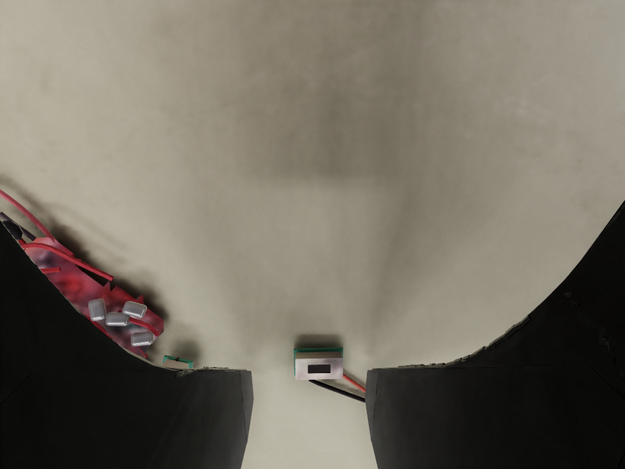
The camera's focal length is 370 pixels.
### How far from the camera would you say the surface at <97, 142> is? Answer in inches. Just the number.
4.1

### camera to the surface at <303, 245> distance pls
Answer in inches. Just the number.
4.4

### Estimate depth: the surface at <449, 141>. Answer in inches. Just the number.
4.2

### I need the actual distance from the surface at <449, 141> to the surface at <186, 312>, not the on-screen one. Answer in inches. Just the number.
3.8

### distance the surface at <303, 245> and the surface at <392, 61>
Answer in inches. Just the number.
2.3

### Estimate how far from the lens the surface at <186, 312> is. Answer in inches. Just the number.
4.6

